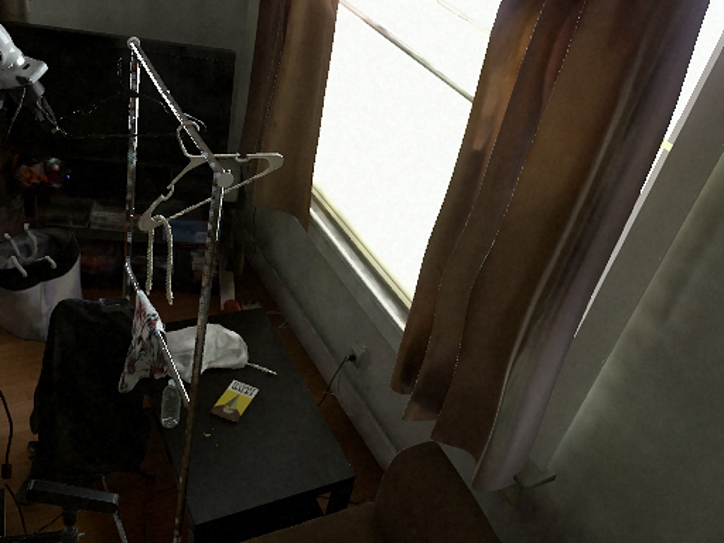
Tell me: the metal clothes rack at pixel <228, 178> or the white floral cloth at pixel <146, 347>, which is nearer the camera?
Answer:
the metal clothes rack
How far off is point <362, 344> from whoever took this picture (feet)? A rough figure will do.
Answer:
10 ft
What is the distance between the camera and the yellow book at pixel <235, 398> (feet)? A rough figure will do.
Answer:
9 ft
So how far away from us is the brown curtain at pixel <584, 72> in this picture (feet)? A rough figure will do.
Answer:
5 ft
Is the gap between the camera and the plastic water bottle at pixel <170, 422> smaller than 5 ft? True or false?
Answer:
false
